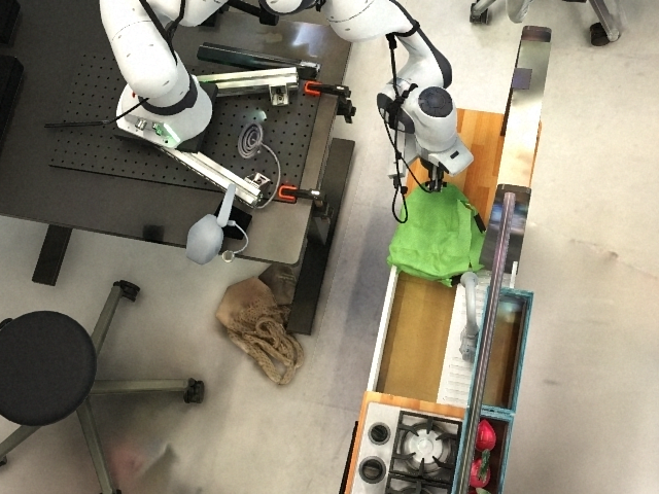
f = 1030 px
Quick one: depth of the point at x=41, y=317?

Approx. 2.63 m

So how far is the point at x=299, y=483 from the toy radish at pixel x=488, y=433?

Approx. 0.89 m

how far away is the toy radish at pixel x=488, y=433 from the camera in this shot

Approx. 2.09 m

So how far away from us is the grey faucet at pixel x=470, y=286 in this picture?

Approx. 2.14 m

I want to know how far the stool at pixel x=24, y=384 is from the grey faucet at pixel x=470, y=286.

Approx. 1.18 m

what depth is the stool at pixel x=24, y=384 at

Approx. 2.58 m

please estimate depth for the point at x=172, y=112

Approx. 2.23 m

